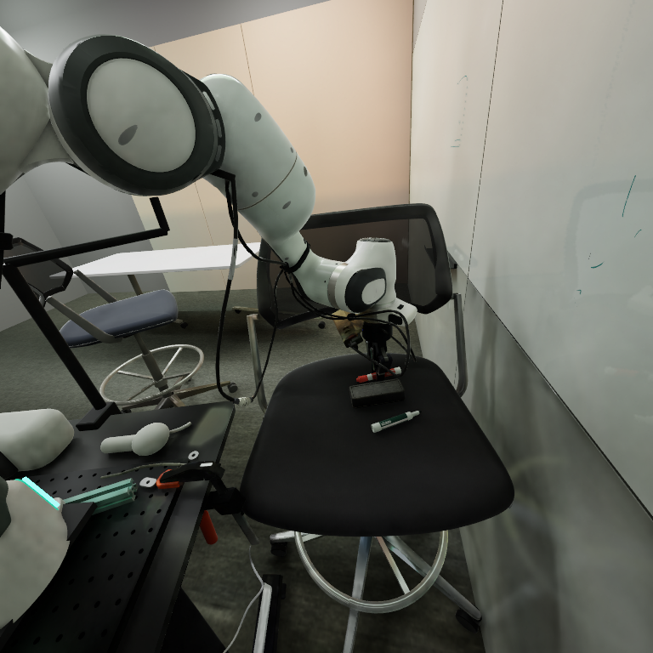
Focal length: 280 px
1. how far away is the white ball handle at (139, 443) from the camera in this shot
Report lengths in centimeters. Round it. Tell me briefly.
The white ball handle at (139, 443) has a depth from the camera of 50 cm.
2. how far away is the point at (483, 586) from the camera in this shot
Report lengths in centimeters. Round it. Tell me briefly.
The point at (483, 586) has a depth from the camera of 82 cm.
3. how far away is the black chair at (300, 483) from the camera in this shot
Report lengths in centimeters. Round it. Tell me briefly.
The black chair at (300, 483) has a depth from the camera of 52 cm.
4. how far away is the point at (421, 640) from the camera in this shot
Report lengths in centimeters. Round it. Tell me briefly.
The point at (421, 640) has a depth from the camera of 84 cm.
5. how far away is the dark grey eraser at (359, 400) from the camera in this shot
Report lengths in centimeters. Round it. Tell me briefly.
The dark grey eraser at (359, 400) has a depth from the camera of 65 cm.
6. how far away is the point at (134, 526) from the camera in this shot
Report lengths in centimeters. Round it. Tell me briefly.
The point at (134, 526) has a depth from the camera of 40 cm.
